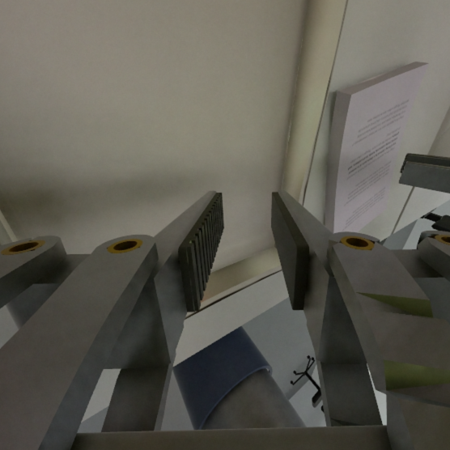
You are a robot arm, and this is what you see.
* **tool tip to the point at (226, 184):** 13.1 cm
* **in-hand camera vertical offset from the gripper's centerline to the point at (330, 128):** 5.5 cm up
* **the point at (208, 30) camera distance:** 16.4 cm
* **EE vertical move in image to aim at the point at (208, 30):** up
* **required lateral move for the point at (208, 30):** left
